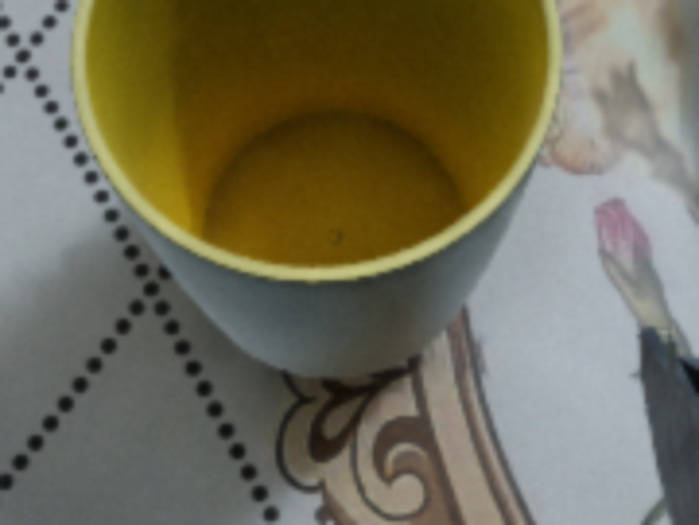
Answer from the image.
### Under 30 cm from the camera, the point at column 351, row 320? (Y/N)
Y

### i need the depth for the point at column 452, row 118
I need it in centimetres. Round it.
28

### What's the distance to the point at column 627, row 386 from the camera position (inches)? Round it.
11

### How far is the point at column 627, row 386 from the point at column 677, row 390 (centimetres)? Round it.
14

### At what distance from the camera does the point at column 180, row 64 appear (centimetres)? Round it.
25

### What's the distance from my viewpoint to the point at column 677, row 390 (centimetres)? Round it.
15

